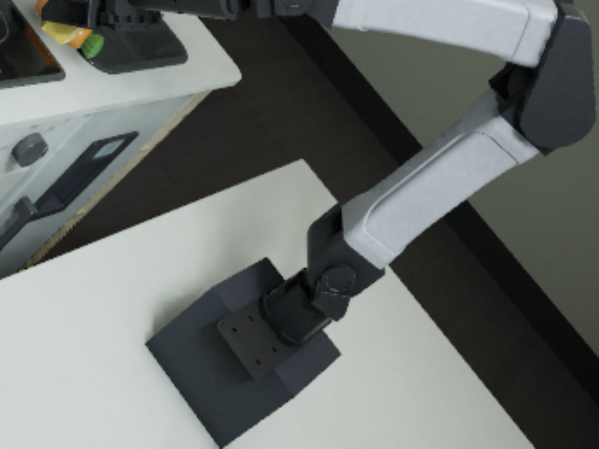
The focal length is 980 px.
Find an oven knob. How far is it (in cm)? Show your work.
Location: (37, 142)
Opposite edges: (15, 160), (44, 138)
Size in pixels = √((44 - 15)² + (160 - 138)²) = 36 px
Real size ≈ 4.0 cm
Distance from the camera = focal length × real size / size in pixels = 980 × 4.0 / 36 = 108.9 cm
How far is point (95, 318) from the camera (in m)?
1.062
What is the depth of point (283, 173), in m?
1.612
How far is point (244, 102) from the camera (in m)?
2.809
